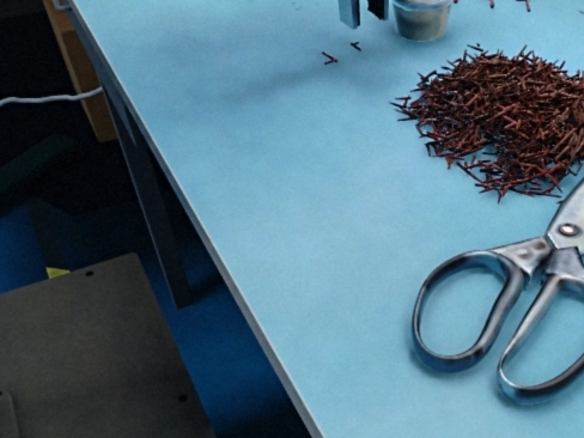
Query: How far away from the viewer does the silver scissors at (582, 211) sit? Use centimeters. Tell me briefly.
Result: About 39.3 cm.
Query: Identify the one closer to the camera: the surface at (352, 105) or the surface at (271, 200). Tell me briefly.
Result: That would be the surface at (271, 200).
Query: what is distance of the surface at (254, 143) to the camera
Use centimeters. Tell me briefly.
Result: Around 49.7 cm.
